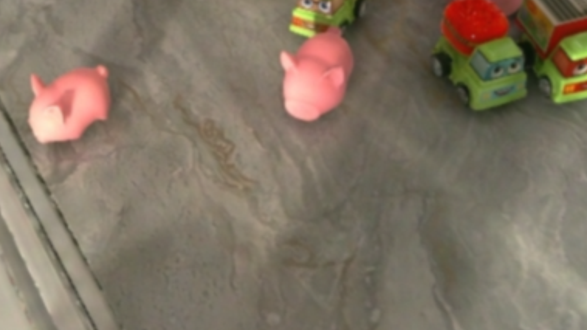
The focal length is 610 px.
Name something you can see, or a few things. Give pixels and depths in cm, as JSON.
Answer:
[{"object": "green plastic toy", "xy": [501, 79], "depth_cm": 29.5}, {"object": "pink plastic toy", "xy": [319, 59], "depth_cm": 30.1}]

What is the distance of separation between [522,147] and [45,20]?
0.965ft

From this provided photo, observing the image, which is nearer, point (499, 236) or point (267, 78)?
point (499, 236)

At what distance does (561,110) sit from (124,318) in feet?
0.735

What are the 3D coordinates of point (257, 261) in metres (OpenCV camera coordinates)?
(-0.016, 0.042, 0.267)

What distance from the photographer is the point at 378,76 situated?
0.328 m

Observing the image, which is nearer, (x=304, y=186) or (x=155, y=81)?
(x=304, y=186)

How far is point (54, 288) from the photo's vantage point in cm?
26.9

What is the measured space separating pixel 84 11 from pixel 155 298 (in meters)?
0.215

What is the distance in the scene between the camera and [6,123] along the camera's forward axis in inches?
14.14

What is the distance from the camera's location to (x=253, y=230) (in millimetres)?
277

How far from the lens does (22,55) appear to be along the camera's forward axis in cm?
36.5

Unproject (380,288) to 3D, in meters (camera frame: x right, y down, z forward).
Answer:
(0.035, 0.051, 0.255)

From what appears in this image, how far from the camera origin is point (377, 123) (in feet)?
1.012

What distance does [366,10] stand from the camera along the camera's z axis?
0.356 metres

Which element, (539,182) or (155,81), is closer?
(539,182)

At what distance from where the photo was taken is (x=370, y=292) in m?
0.255
